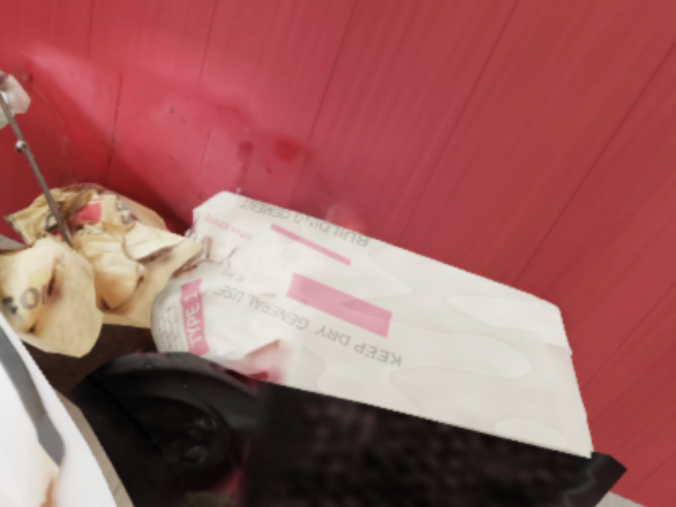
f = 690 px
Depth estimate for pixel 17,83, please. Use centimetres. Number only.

119.5

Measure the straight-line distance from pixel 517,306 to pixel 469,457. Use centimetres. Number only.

26.7

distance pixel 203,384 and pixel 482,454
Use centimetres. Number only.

44.7

